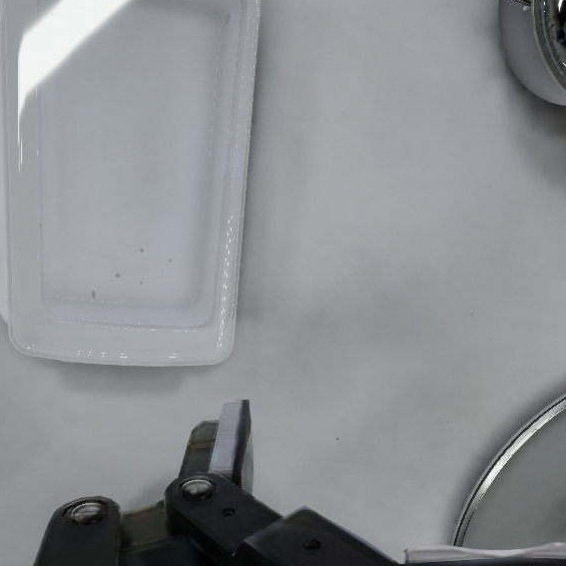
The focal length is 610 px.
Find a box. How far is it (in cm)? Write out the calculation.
Position in the image: (104, 212)
Edges: (3, 152), (248, 152)
Span in the image = 248 - 3 = 245 px
Physical span ≈ 7.6 cm
Distance = focal length · physical span / span in the image = 610 · 7.6 / 245 = 18.9 cm
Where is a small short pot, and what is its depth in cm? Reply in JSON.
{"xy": [534, 76], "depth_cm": 27.6}
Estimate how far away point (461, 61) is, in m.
0.283
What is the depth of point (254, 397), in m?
0.316
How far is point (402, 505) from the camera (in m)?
0.351
